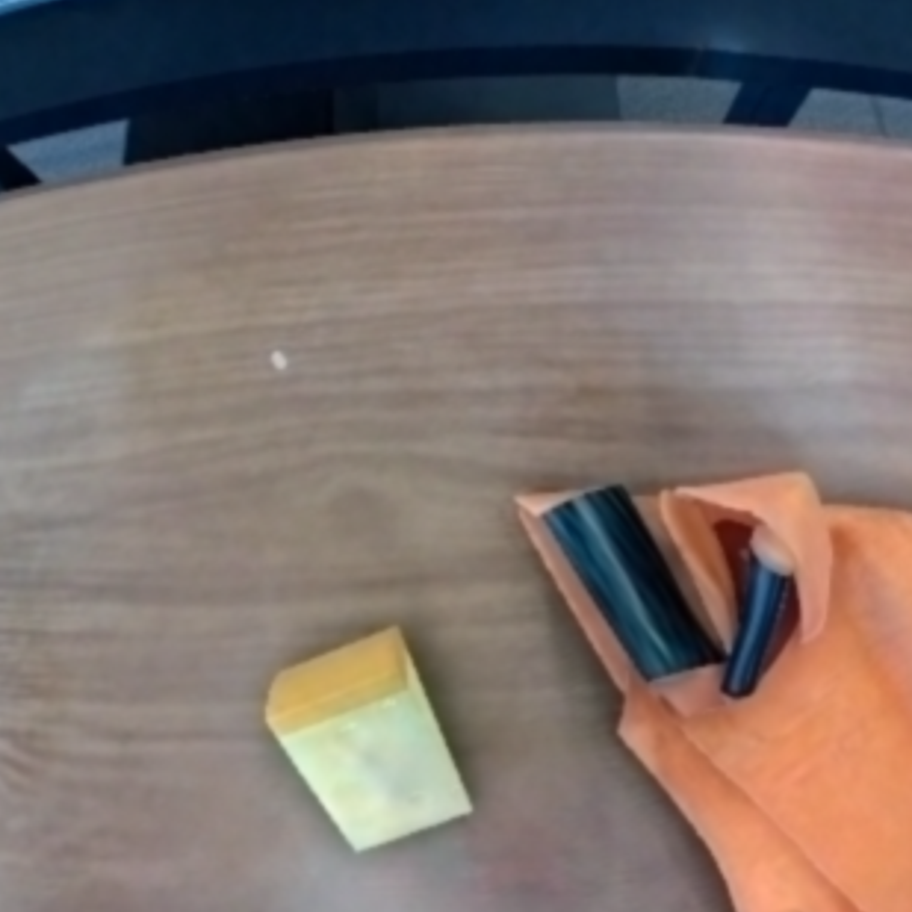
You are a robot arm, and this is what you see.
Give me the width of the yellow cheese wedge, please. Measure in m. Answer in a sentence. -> The real width of the yellow cheese wedge is roughly 0.039 metres.
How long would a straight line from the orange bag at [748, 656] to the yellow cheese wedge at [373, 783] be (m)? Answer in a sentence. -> The straight-line distance between the orange bag at [748, 656] and the yellow cheese wedge at [373, 783] is 0.105 metres.
